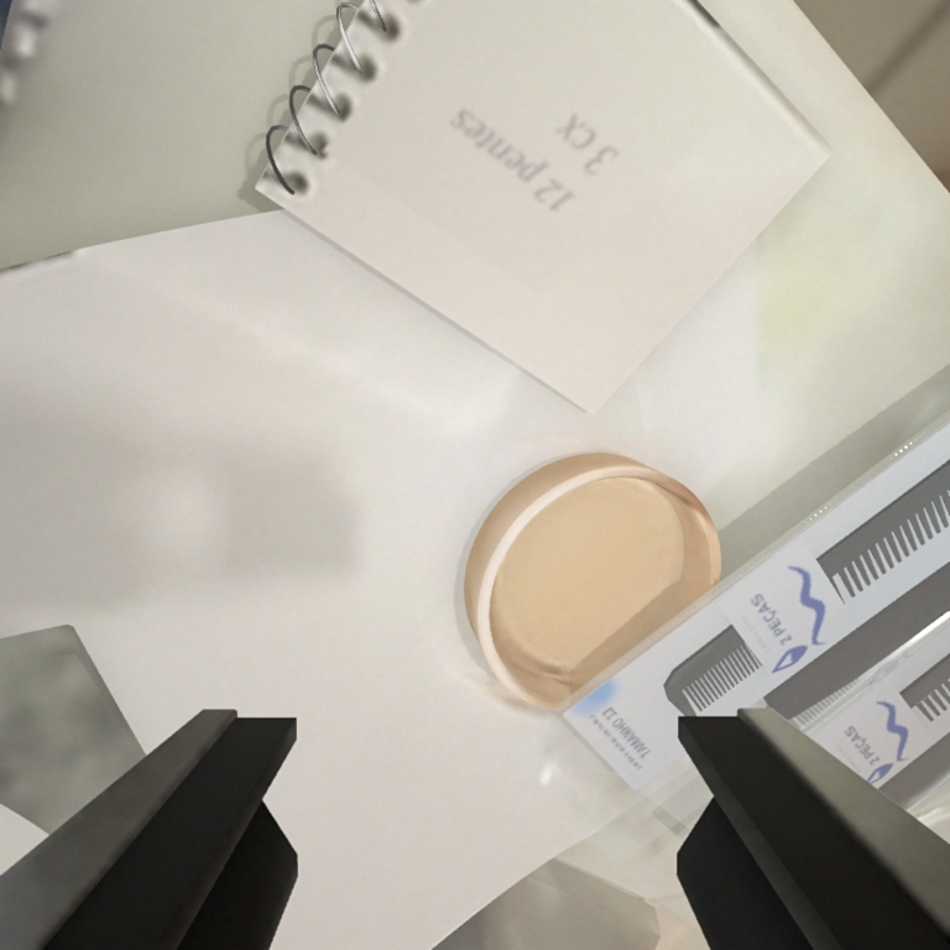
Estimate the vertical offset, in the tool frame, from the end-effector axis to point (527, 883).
11.3 cm down.

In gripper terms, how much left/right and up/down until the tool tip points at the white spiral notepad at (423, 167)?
1.4 cm left and 10.9 cm up.

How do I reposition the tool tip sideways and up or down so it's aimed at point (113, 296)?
8.6 cm left and 7.6 cm up.

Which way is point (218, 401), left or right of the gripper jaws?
Left.

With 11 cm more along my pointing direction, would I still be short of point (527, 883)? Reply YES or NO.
YES.

